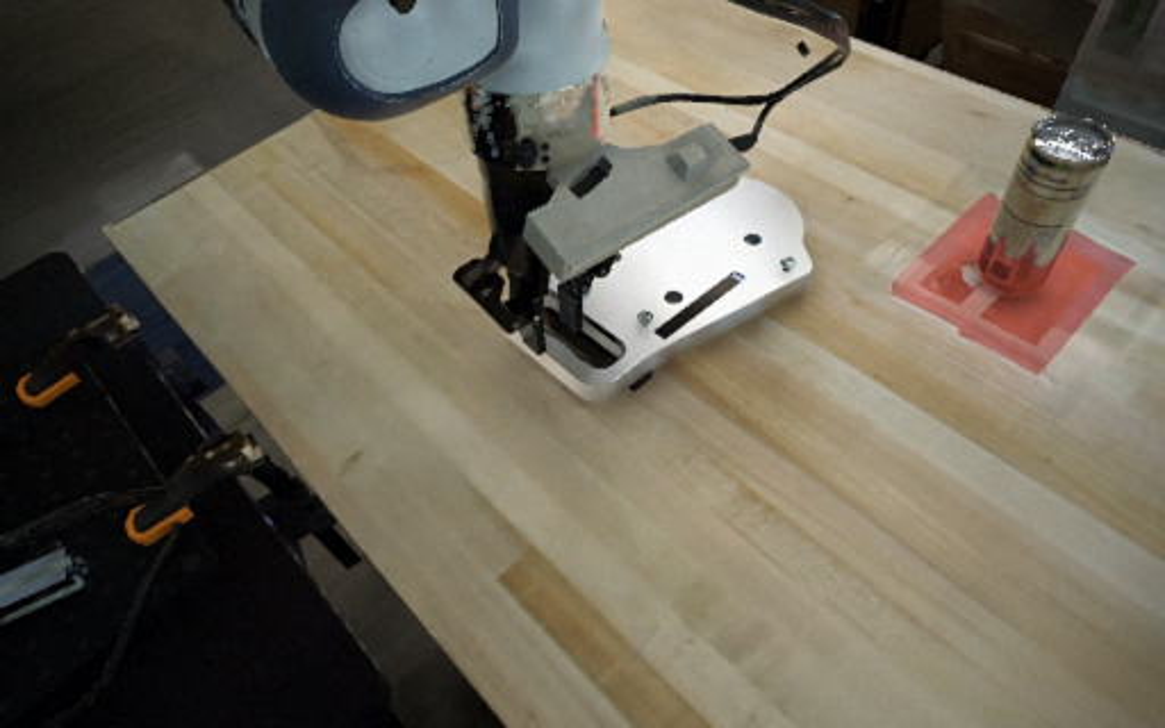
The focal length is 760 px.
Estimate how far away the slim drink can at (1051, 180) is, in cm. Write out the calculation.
Physical size ≈ 13.7 cm
Edge pixels: (997, 290), (1083, 118)
Size in pixels = sqrt((1083 - 997)^2 + (290 - 118)^2) = 192 px
Depth = focal length * physical size / size in pixels = 760 * 13.7 / 192 = 54.2 cm
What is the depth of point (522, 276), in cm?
50.4
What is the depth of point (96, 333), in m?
0.596
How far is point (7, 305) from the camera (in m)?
0.717
